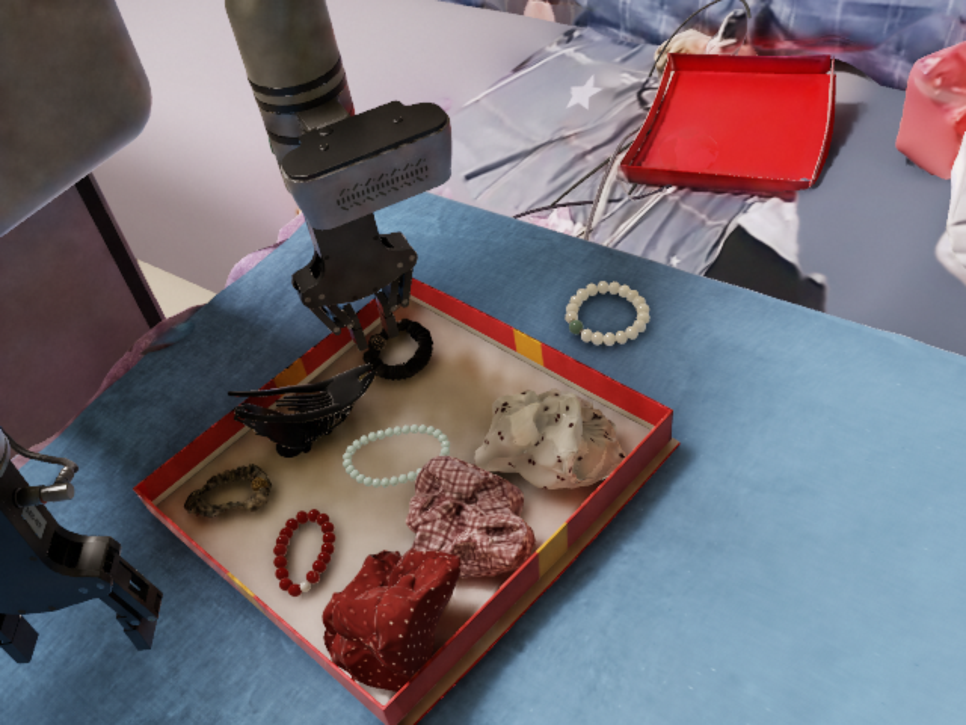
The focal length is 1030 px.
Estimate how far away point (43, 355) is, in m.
0.927
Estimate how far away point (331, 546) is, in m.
0.681
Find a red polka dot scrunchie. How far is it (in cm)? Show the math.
Location: (372, 641)
Opposite edges: (359, 682), (406, 551)
Size in pixels = √((406 - 359)² + (682 - 551)²) = 139 px
Real size ≈ 8.1 cm
Depth = focal length · real size / size in pixels = 1030 · 8.1 / 139 = 60.0 cm
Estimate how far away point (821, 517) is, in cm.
65.4
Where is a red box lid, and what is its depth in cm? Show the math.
Location: (716, 94)
Opposite edges: (644, 122), (832, 124)
Size in pixels = √((832 - 644)² + (124 - 122)²) = 188 px
Real size ≈ 26.6 cm
Depth = focal length · real size / size in pixels = 1030 · 26.6 / 188 = 145.7 cm
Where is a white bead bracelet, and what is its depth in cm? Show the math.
Location: (596, 337)
Opposite edges: (566, 308), (650, 318)
Size in pixels = √((650 - 566)² + (318 - 308)²) = 85 px
Real size ≈ 6.6 cm
Depth = focal length · real size / size in pixels = 1030 · 6.6 / 85 = 80.0 cm
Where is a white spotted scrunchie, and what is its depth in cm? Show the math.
Location: (560, 447)
Opposite edges: (539, 487), (570, 392)
Size in pixels = √((570 - 539)² + (487 - 392)²) = 100 px
Real size ≈ 6.6 cm
Depth = focal length · real size / size in pixels = 1030 · 6.6 / 100 = 68.0 cm
